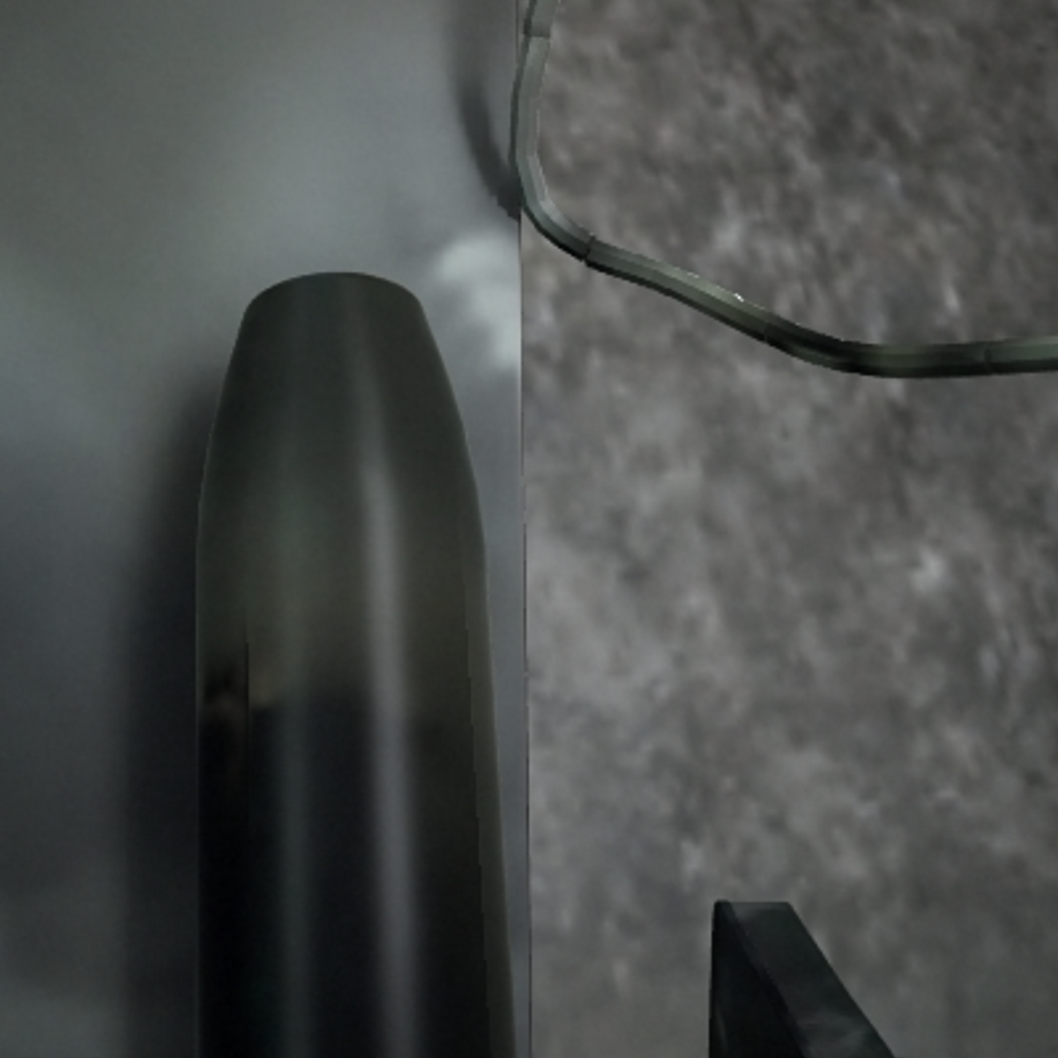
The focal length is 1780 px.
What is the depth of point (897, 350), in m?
0.240
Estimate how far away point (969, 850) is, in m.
1.270
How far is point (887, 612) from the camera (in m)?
1.325
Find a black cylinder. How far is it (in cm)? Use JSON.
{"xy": [305, 617], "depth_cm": 21.6}
